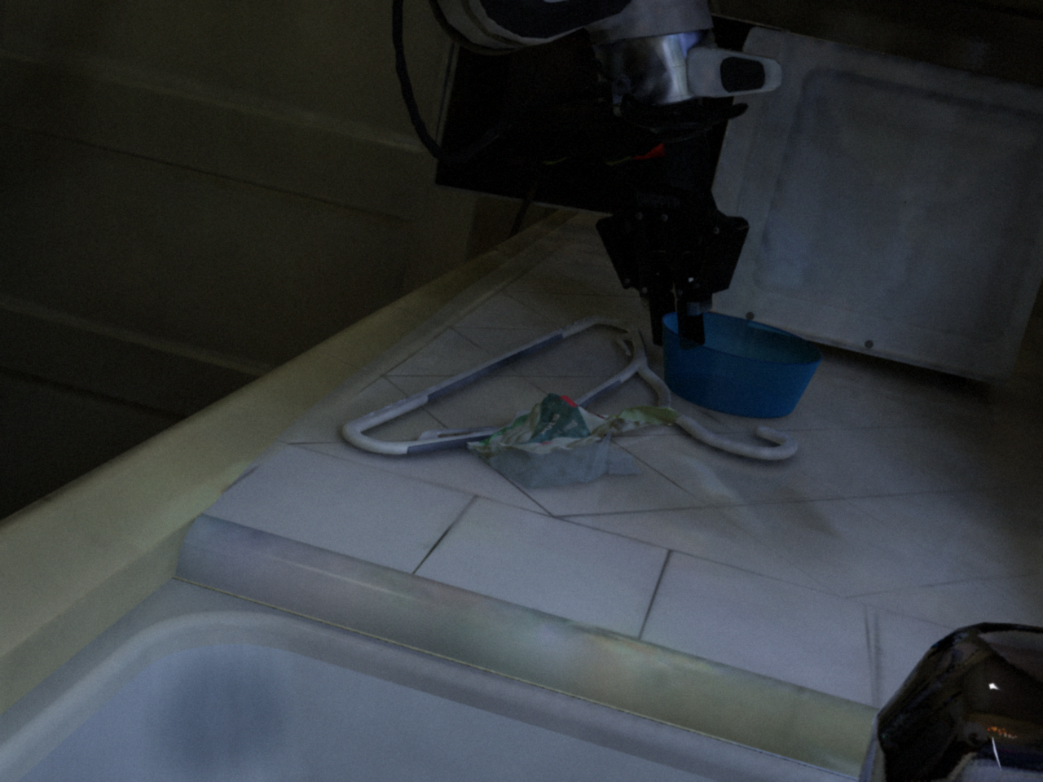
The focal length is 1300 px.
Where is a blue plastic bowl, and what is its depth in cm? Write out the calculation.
Position in the image: (723, 380)
Edge pixels: (663, 348), (807, 384)
Span in pixels = √((807 - 663)² + (384 - 348)²) = 148 px
Real span ≈ 10.5 cm
Depth = focal length × real span / span in pixels = 1300 × 10.5 / 148 = 92.2 cm
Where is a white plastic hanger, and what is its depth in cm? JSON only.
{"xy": [352, 433], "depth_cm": 72.9}
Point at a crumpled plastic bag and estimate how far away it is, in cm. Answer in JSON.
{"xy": [565, 457], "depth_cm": 71.5}
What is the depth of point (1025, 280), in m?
1.081
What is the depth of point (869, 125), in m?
1.072
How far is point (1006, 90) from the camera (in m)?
1.047
